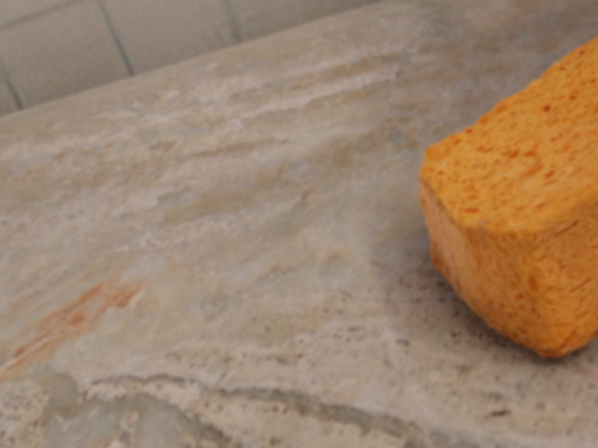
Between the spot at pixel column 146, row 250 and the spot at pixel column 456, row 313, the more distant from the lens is the spot at pixel column 146, row 250.
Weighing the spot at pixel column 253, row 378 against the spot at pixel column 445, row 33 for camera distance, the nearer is the spot at pixel column 253, row 378.
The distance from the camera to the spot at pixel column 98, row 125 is 14 in.
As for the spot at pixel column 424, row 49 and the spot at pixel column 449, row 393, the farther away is the spot at pixel column 424, row 49.
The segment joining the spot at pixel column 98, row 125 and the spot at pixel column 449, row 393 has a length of 9 in.
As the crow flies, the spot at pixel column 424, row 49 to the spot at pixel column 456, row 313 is 6 in.
